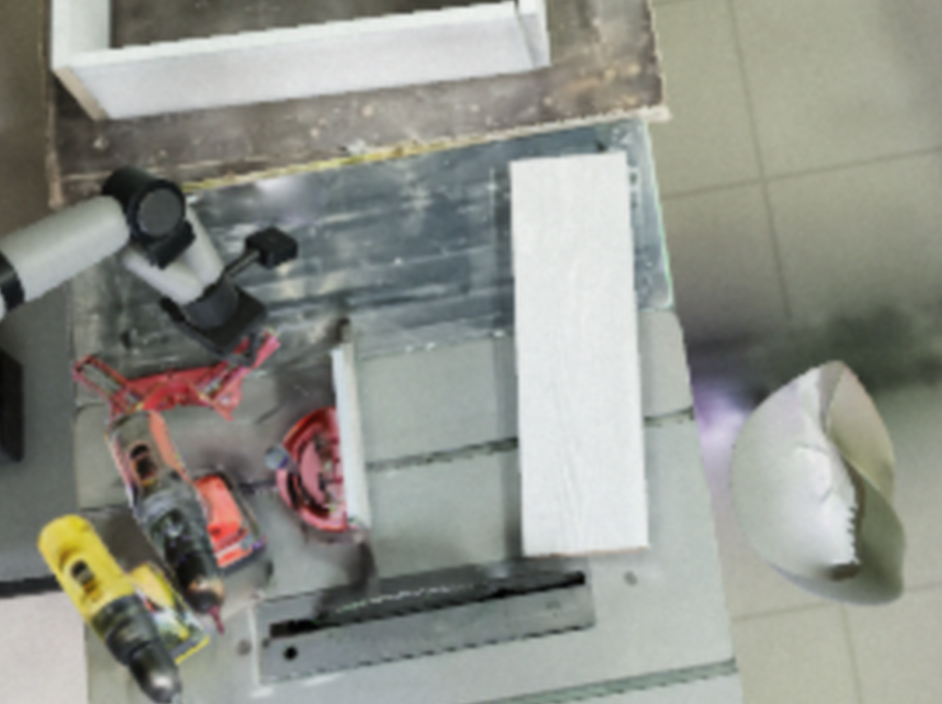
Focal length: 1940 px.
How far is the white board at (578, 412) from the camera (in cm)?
220.7
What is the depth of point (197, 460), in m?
2.113
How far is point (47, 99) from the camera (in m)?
2.260
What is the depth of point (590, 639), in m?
2.024
